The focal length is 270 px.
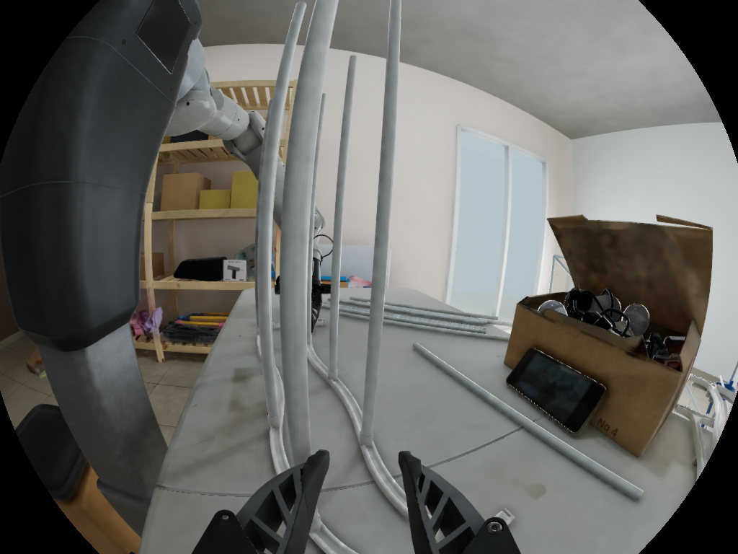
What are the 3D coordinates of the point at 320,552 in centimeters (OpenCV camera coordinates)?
(-3.8, 21.2, 12.4)

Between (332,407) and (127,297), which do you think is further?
(332,407)

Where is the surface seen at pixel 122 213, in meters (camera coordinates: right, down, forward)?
(-0.238, -0.061, 0.173)

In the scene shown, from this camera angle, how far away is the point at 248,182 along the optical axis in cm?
146.9

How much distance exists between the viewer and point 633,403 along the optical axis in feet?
0.617

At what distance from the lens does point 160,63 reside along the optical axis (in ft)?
0.491

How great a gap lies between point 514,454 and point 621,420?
0.166 m

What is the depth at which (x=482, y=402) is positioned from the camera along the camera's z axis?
346mm

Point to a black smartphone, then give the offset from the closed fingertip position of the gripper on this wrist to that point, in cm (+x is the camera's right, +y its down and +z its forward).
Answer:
(552, 376), offset (28.5, 5.5, 20.6)

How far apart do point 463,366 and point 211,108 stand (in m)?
0.647

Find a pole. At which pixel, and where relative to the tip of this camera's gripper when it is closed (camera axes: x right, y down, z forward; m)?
(301, 154), offset (-0.022, -0.145, -0.018)

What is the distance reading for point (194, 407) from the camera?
271 mm

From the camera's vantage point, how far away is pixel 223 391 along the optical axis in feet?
1.059

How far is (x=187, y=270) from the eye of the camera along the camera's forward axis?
143.0cm

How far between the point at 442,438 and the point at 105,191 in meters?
0.437

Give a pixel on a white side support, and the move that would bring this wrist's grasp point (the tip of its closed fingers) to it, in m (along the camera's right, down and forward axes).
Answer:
(370, 453), offset (0.006, 0.091, 0.126)

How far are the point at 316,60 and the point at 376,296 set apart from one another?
175 millimetres

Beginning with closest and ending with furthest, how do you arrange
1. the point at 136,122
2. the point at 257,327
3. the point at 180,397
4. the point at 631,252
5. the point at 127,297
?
1. the point at 136,122
2. the point at 127,297
3. the point at 631,252
4. the point at 257,327
5. the point at 180,397

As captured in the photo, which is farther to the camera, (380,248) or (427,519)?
(380,248)

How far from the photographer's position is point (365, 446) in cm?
24.7
